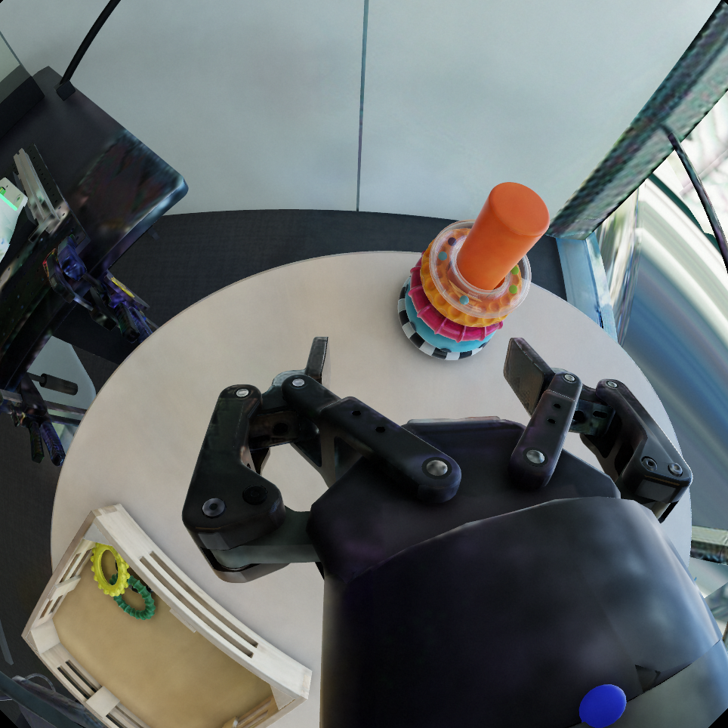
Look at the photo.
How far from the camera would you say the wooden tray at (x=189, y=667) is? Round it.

26 cm

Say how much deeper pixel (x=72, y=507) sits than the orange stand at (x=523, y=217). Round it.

13 cm

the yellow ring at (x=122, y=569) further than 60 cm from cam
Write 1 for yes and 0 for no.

0

